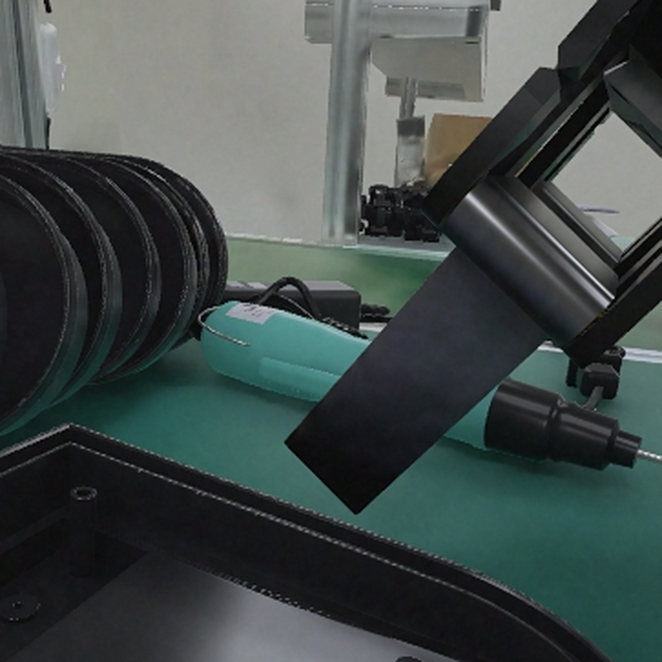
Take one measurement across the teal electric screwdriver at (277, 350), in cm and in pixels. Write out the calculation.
Actual size ≈ 4.1 cm
Endpoints: (266, 388), (289, 312)
Size in the image = √((289 − 266)² + (388 − 312)²) = 79 px
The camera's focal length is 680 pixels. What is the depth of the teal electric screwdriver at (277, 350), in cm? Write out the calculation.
Depth = focal length × actual size / size in the image = 680 × 4.1 / 79 = 35.3 cm
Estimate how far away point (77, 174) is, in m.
0.339
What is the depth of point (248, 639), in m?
0.167
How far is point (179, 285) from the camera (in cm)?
37.0
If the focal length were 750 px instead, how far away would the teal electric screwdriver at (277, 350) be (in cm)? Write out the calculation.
Depth = focal length × actual size / size in the image = 750 × 4.1 / 79 = 38.9 cm
